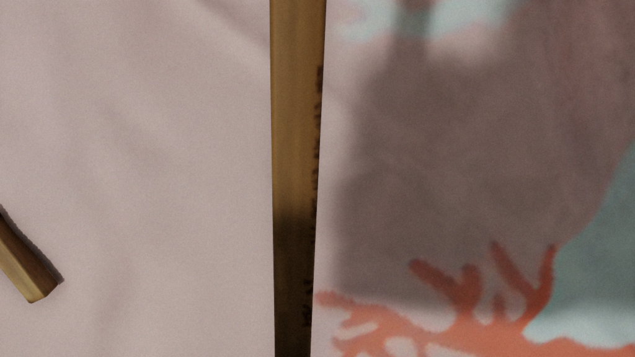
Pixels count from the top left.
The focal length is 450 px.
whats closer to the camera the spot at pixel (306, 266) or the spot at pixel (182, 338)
spot at pixel (306, 266)
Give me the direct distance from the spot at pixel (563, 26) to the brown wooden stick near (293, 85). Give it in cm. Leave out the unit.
8.8
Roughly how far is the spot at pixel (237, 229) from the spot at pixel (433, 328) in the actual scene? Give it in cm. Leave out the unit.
6.8
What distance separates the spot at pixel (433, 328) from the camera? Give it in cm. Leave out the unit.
14.1
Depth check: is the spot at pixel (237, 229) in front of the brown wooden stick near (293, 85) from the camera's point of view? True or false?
false
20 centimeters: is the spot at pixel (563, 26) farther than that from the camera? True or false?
false
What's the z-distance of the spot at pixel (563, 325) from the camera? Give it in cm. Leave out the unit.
13.8
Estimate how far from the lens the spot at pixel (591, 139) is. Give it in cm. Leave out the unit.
12.2
